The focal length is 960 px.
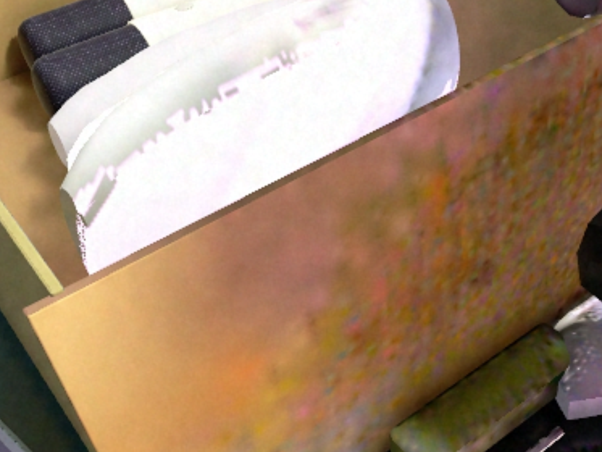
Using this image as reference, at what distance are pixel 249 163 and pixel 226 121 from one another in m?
0.016

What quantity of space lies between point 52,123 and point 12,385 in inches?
4.05

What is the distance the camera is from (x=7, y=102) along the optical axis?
443 mm

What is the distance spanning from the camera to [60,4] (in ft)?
1.488

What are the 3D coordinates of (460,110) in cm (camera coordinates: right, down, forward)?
(3.8, -2.7, 22.7)

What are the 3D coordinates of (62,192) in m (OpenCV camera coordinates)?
(-0.070, -0.010, 0.288)

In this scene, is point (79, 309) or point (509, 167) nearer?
point (79, 309)

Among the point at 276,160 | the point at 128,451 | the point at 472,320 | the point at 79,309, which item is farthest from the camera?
the point at 276,160

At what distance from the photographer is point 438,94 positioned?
0.351m

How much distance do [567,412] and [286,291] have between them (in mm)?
111

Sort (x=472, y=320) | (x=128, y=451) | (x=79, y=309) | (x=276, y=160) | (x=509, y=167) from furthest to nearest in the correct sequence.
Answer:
(x=276, y=160) > (x=472, y=320) > (x=509, y=167) > (x=128, y=451) > (x=79, y=309)

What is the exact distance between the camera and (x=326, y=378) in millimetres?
251

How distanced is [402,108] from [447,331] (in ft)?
0.317

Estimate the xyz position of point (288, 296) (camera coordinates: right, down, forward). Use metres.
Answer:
(-0.003, 0.016, 0.226)

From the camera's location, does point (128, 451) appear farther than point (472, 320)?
No

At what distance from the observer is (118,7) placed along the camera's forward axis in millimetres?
439

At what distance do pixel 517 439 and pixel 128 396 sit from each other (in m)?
0.128

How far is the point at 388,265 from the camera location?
0.241 meters

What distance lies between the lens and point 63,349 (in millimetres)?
196

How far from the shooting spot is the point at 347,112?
316mm

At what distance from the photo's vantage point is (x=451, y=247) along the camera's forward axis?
0.829 ft

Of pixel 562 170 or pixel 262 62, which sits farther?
pixel 262 62

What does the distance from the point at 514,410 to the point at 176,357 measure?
0.112m
